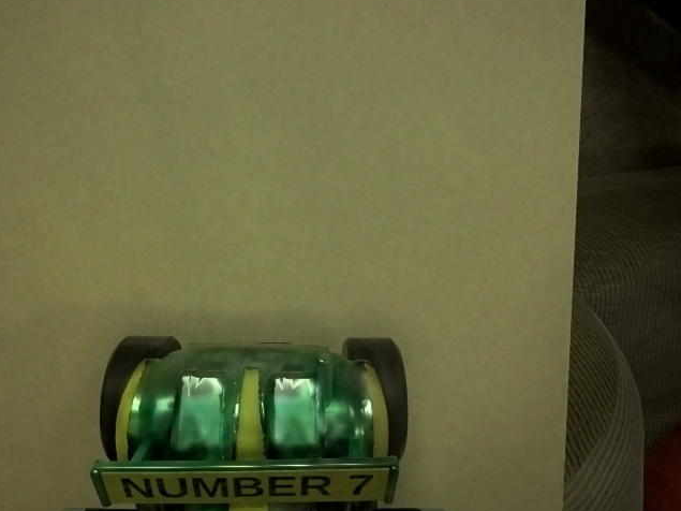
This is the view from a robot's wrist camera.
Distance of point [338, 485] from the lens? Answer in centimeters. Roughly 8.0cm
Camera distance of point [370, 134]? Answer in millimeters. Roughly 116mm
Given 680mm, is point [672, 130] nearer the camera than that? No
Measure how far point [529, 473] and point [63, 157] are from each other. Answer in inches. Roughly 6.5in
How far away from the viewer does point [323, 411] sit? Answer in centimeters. Roughly 8.9cm
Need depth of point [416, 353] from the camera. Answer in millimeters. Roughly 141mm
